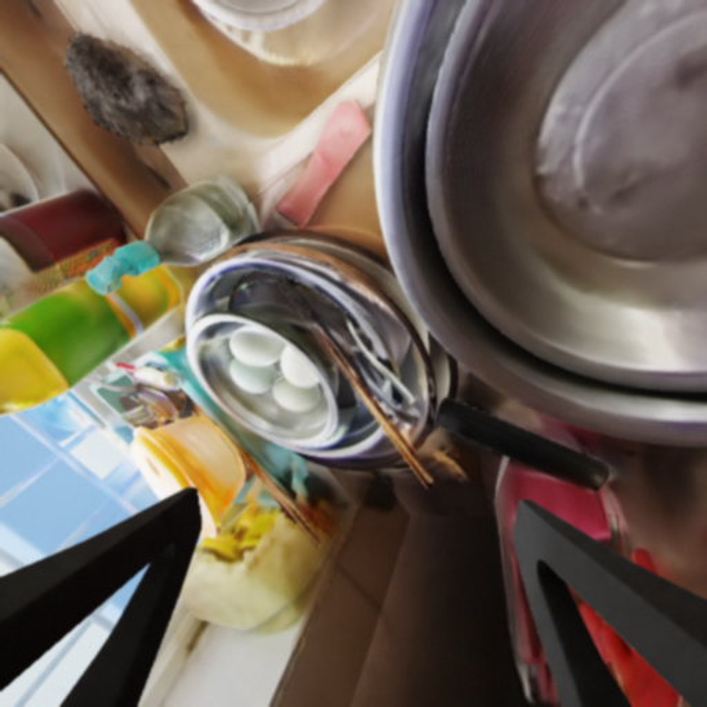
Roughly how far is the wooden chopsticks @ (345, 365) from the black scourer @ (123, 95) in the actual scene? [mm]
About 326 millimetres
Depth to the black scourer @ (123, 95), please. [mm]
About 357 millimetres
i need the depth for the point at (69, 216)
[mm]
About 381 millimetres
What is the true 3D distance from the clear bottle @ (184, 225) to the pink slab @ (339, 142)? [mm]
About 166 millimetres
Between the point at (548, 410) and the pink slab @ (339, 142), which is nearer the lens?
The point at (548, 410)
